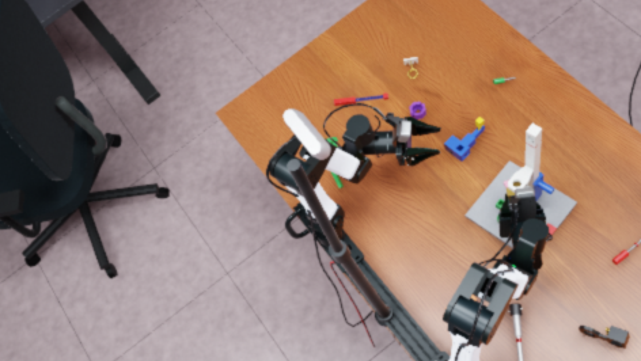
[request] Between pixel column 436, row 139 and pixel column 83, row 230, which is further from where the shot was taken?
A: pixel column 83, row 230
B: pixel column 436, row 139
[reply] A
[request] Pixel column 295, row 33 or pixel column 546, row 297, which one's closer?
A: pixel column 546, row 297
B: pixel column 295, row 33
[reply] A
[request] From where this photo was taken, how far away is pixel column 484, row 308?
A: 1.34 m
B: 2.72 m
[reply] A
[request] Along the viewing direction, how far away is pixel column 270, row 339?
A: 0.61 m
B: 1.26 m
C: 0.29 m
D: 2.62 m
[reply] D
[request] How much is the distance from pixel column 546, row 297 to pixel column 83, row 230?
A: 3.77 m
B: 1.97 m
[reply] B
